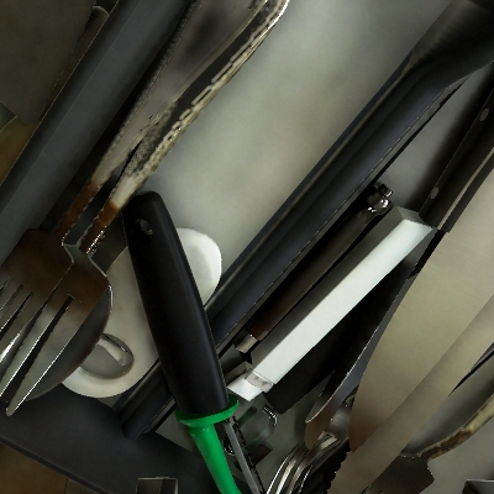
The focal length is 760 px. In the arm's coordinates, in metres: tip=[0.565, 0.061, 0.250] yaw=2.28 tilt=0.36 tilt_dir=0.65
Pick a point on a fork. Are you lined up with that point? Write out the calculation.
Fork: at (204, 33)
Spot straight below the gripper: (252, 178)
Error right in the image ≈ -0.023 m
Error up in the image ≈ 0.064 m
Image right, in the arm's axes = (cos(yaw), sin(yaw)) = (cos(2.28), sin(2.28)) = (-0.651, 0.759)
Image up, in the arm's axes = (-sin(yaw), cos(yaw)) = (-0.759, -0.651)
Move = error right * image right + error up * image up = -0.023 * (-0.651, 0.759) + 0.064 * (-0.759, -0.651) = (-0.034, -0.059) m
Target = tip + move = (0.565, 0.061) + (-0.034, -0.059) = (0.531, 0.002) m
Distance to move = sqrt((-0.034)^2 + (-0.059)^2) = 0.068 m
Lined up (within 0.02 m)? 0.068 >= 0.02, so no
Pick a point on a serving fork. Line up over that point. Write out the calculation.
Serving fork: at (148, 152)
Spot straight below the gripper: (252, 178)
Error right in the image ≈ -0.044 m
Error up in the image ≈ 0.018 m
Image right, in the arm's axes = (cos(yaw), sin(yaw)) = (cos(2.28), sin(2.28)) = (-0.651, 0.759)
Image up, in the arm's axes = (-sin(yaw), cos(yaw)) = (-0.759, -0.651)
Move = error right * image right + error up * image up = -0.044 * (-0.651, 0.759) + 0.018 * (-0.759, -0.651) = (0.015, -0.045) m
Target = tip + move = (0.565, 0.061) + (0.015, -0.045) = (0.580, 0.016) m
Distance to move = sqrt(0.015^2 + (-0.045)^2) = 0.047 m
Lined up already (within 0.02 m)? 0.047 >= 0.02, so no
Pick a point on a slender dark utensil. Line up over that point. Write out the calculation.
Slender dark utensil: at (247, 337)
Spot straight below the gripper: (252, 178)
Error right in the image ≈ 0.001 m
Error up in the image ≈ -0.075 m
Image right, in the arm's axes = (cos(yaw), sin(yaw)) = (cos(2.28), sin(2.28)) = (-0.651, 0.759)
Image up, in the arm's axes = (-sin(yaw), cos(yaw)) = (-0.759, -0.651)
Move = error right * image right + error up * image up = 0.001 * (-0.651, 0.759) + (-0.075) * (-0.759, -0.651) = (0.056, 0.050) m
Target = tip + move = (0.565, 0.061) + (0.056, 0.050) = (0.621, 0.111) m
Distance to move = sqrt(0.056^2 + 0.050^2) = 0.075 m
Lined up already (within 0.02 m)? 0.075 >= 0.02, so no
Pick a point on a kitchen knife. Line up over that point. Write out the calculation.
Kitchen knife: at (478, 158)
Spot straight below the gripper: (252, 178)
Error right in the image ≈ 0.089 m
Error up in the image ≈ 0.019 m
Image right, in the arm's axes = (cos(yaw), sin(yaw)) = (cos(2.28), sin(2.28)) = (-0.651, 0.759)
Image up, in the arm's axes = (-sin(yaw), cos(yaw)) = (-0.759, -0.651)
Move = error right * image right + error up * image up = 0.089 * (-0.651, 0.759) + 0.019 * (-0.759, -0.651) = (-0.072, 0.055) m
Target = tip + move = (0.565, 0.061) + (-0.072, 0.055) = (0.493, 0.116) m
Distance to move = sqrt((-0.072)^2 + 0.055^2) = 0.091 m
Lined up already (within 0.02 m)? 0.091 >= 0.02, so no
